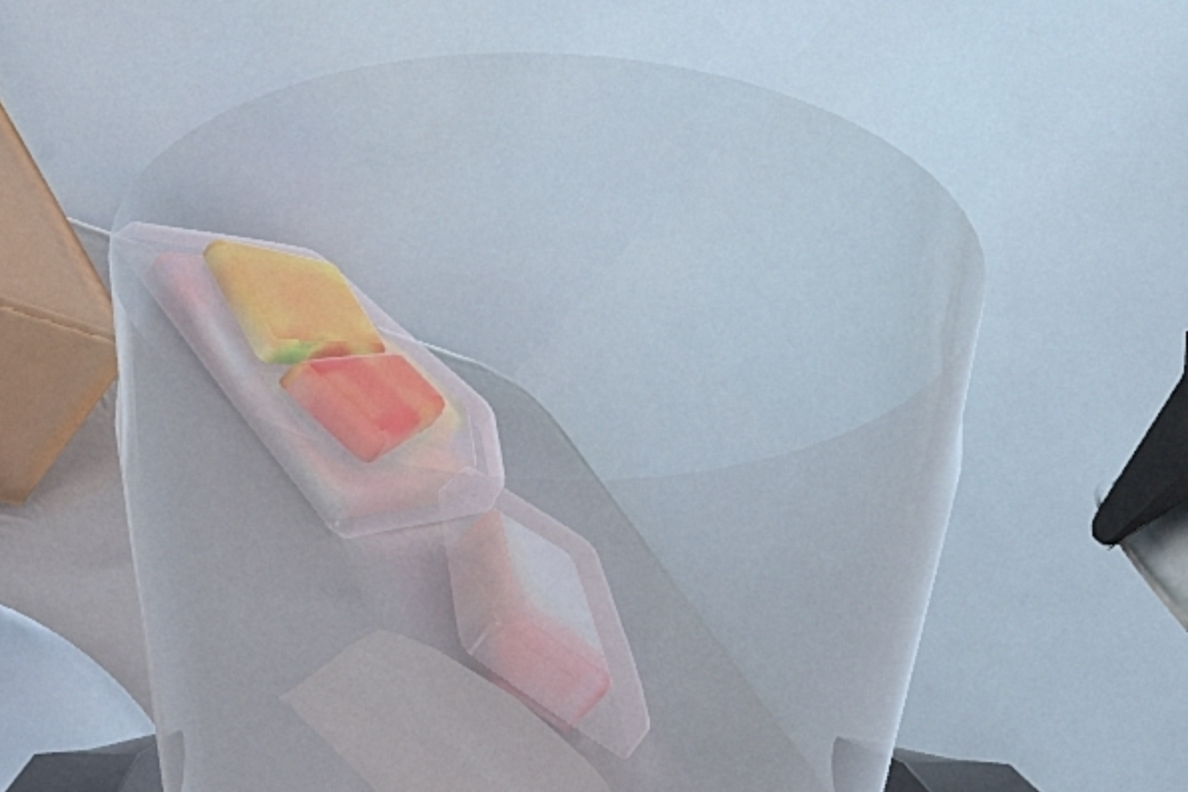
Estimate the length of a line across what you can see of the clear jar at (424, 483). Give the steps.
Actual size ≈ 8.0 cm
Endpoints: (122, 480), (956, 489)
Apparent size = √((956 - 122)² + (489 - 480)²) = 834 px
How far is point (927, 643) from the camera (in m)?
0.605
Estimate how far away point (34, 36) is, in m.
0.510
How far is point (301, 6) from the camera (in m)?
0.549
